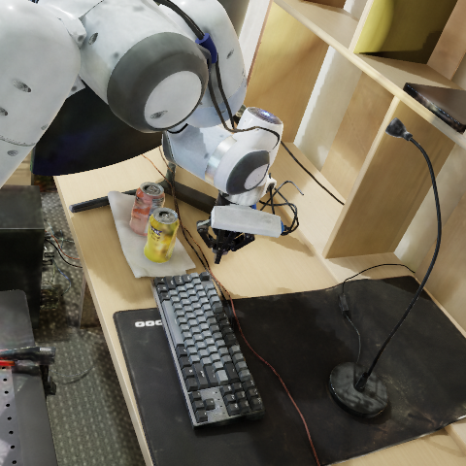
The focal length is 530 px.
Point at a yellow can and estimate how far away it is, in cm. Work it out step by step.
Position in the image: (163, 233)
Endpoints: (155, 262), (167, 207)
Apparent span = sqrt((167 - 155)^2 + (262 - 207)^2) = 56 px
Actual span: about 12.6 cm
Depth = focal length * actual span / apparent span = 530 * 12.6 / 56 = 119.2 cm
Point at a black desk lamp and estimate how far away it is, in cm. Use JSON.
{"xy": [354, 382], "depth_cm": 105.8}
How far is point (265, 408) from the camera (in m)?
0.974
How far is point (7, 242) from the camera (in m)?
1.628
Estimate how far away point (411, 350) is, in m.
1.173
